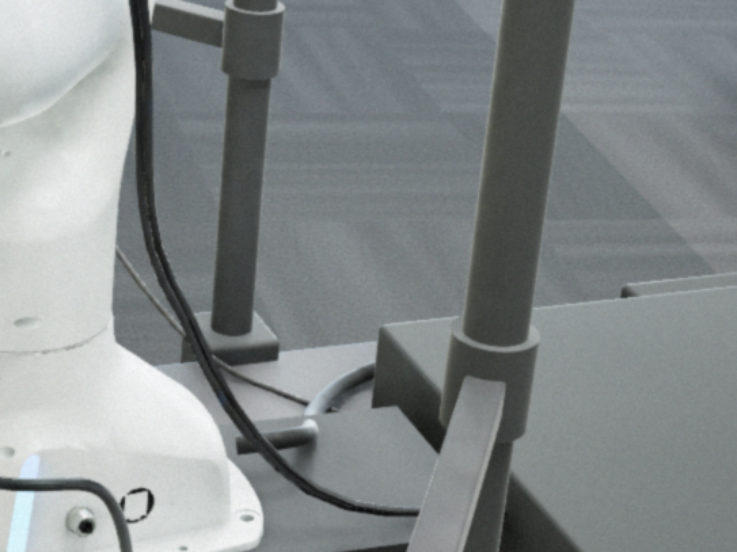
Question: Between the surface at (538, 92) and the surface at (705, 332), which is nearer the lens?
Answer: The surface at (538, 92).

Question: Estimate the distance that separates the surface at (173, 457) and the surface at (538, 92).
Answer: About 0.39 m apart.

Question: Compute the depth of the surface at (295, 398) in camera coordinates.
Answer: It's 1.55 m away.

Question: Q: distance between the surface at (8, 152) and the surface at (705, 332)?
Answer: 0.60 m

